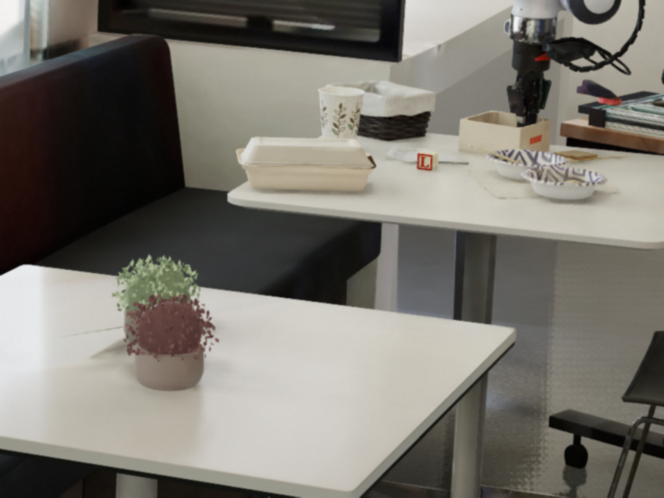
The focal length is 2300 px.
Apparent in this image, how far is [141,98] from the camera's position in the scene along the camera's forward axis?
494.8 cm

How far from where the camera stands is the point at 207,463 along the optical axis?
8.533 ft

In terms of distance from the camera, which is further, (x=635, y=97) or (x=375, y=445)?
(x=635, y=97)

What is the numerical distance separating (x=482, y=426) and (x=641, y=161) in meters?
0.604

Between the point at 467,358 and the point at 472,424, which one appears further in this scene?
the point at 472,424

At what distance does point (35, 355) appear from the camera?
116.65 inches

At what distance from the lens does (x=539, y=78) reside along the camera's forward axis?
4.413 m

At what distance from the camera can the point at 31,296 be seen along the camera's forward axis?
3.233 metres

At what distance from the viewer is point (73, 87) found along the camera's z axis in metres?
4.636

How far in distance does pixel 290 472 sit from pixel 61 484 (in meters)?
0.976

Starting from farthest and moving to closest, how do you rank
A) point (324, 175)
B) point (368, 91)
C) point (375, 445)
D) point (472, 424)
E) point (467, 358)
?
point (368, 91), point (472, 424), point (324, 175), point (467, 358), point (375, 445)

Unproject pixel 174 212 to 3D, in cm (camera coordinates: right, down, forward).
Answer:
(-33.6, -7.8, 490.5)

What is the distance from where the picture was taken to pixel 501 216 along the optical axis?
3883mm

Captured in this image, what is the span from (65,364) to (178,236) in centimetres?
177.9

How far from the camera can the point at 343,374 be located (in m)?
2.941

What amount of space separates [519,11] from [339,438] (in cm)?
180.8

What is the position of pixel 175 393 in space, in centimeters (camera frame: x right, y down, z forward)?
(-19.3, 17.8, 283.7)

